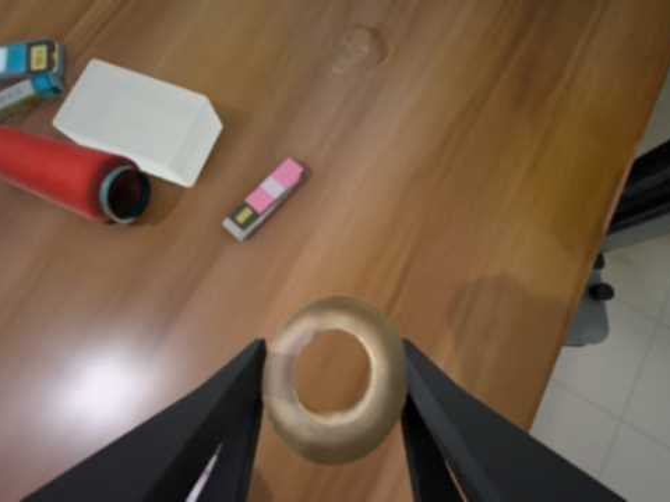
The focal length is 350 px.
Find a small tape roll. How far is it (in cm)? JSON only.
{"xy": [348, 438], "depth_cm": 9.4}
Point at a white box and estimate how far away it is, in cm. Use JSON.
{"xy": [116, 120], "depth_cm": 25.1}
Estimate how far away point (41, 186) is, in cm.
23.8
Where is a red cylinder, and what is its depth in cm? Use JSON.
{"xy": [56, 169], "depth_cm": 23.2}
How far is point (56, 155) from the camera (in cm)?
23.5
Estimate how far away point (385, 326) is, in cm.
10.1
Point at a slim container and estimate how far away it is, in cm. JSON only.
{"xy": [38, 94], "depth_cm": 28.9}
